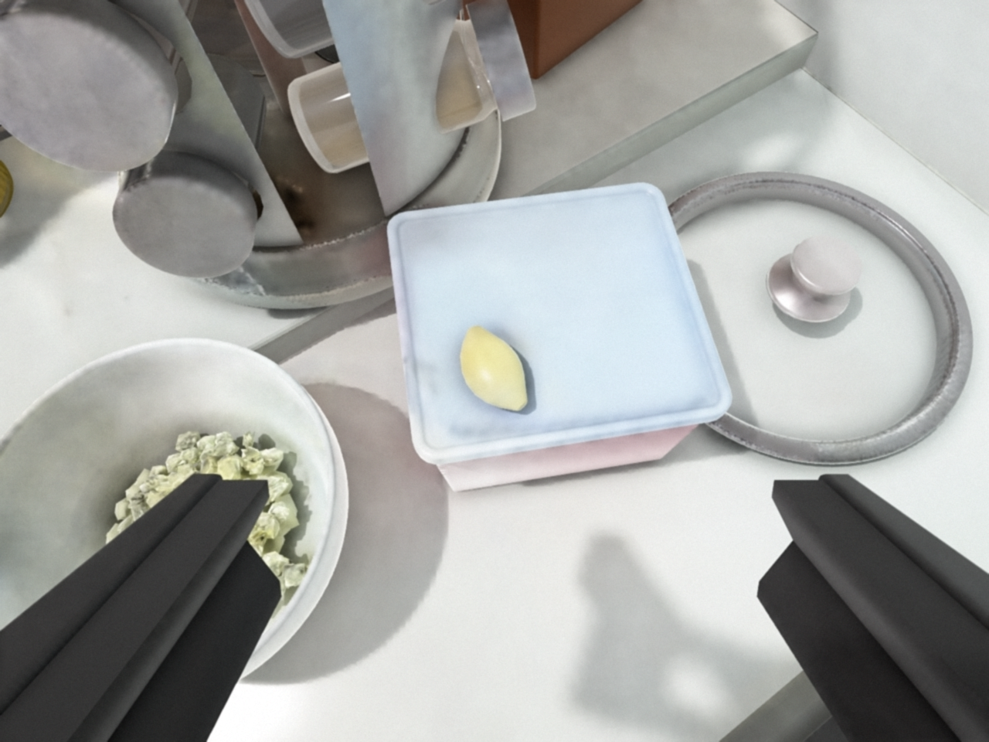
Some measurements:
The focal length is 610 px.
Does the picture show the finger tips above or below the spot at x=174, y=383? below
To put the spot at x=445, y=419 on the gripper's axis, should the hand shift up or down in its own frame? down
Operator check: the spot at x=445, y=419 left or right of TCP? left
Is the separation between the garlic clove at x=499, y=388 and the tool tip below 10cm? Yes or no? yes
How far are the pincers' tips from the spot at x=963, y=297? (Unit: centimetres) 29.0cm
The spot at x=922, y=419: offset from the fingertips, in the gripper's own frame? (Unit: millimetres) right 183mm, down 44mm and forward 148mm
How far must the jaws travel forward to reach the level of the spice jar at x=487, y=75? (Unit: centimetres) 16.2cm
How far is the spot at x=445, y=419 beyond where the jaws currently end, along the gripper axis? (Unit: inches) 3.6in
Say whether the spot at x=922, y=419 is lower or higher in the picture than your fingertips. higher
